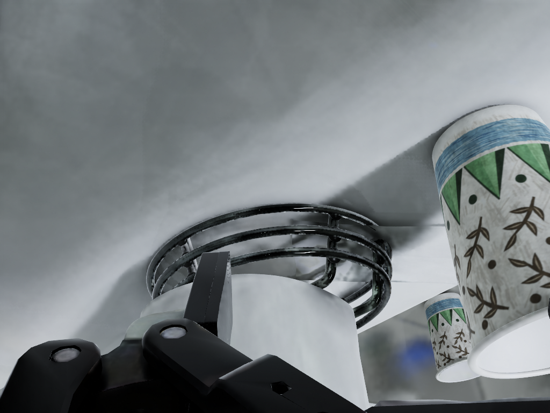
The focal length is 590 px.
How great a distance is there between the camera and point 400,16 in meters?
0.243

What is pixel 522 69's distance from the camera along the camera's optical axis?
0.277 meters

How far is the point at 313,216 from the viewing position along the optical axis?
358 millimetres

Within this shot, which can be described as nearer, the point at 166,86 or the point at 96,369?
the point at 96,369

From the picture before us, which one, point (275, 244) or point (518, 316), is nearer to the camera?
point (518, 316)

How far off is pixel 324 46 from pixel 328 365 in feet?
0.552

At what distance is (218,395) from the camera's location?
90 millimetres

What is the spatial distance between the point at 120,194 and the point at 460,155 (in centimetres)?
17.5

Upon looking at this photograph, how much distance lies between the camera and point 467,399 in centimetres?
96.9

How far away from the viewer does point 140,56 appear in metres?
0.241

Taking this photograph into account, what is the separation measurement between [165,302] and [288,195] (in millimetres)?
93

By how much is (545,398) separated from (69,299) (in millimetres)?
360

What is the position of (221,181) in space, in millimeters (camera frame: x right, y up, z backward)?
(-29, 13, -318)

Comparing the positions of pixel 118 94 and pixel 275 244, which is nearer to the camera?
pixel 118 94

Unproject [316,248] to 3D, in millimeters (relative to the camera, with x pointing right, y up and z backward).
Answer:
(23, -24, -335)

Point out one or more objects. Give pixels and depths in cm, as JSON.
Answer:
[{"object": "black wire paper towel holder", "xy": [334, 236], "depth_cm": 34.5}]

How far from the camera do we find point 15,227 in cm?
32.7

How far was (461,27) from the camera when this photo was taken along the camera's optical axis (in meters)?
0.251
